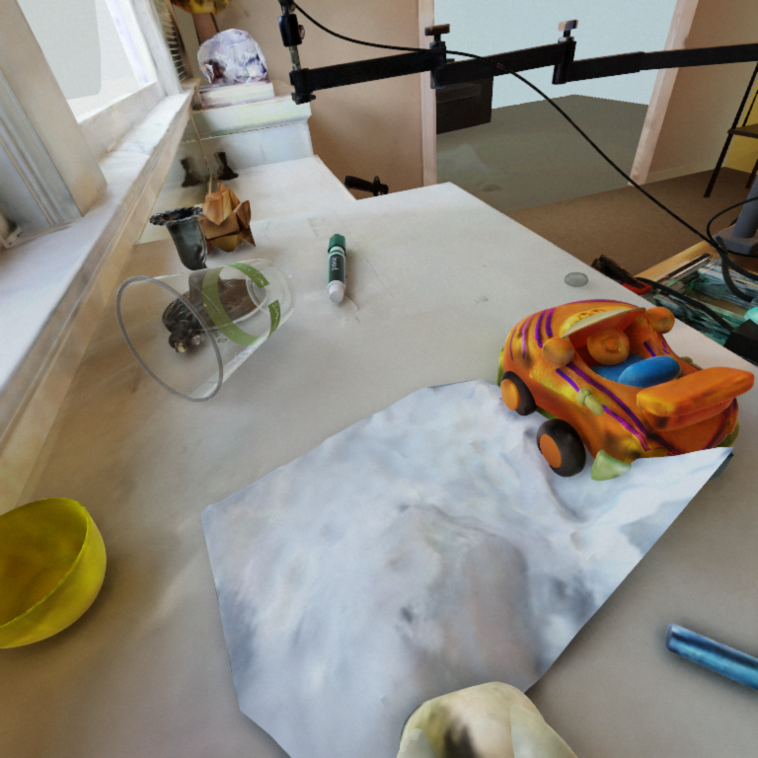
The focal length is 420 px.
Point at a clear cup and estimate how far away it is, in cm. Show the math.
Pixel: (180, 352)
Endpoints: (201, 269), (219, 391)
Span in pixels = √((219 − 201)² + (391 − 269)²) = 123 px
True span ≈ 8.4 cm
Distance = focal length × true span / span in pixels = 420 × 8.4 / 123 = 28.7 cm
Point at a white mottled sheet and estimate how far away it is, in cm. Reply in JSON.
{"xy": [414, 603], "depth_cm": 14.7}
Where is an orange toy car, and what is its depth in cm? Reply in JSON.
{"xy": [551, 365], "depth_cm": 21.2}
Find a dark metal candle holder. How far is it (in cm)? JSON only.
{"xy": [184, 220], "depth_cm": 32.6}
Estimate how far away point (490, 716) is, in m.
0.11
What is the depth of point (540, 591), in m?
0.16
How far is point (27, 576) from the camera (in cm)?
20.0
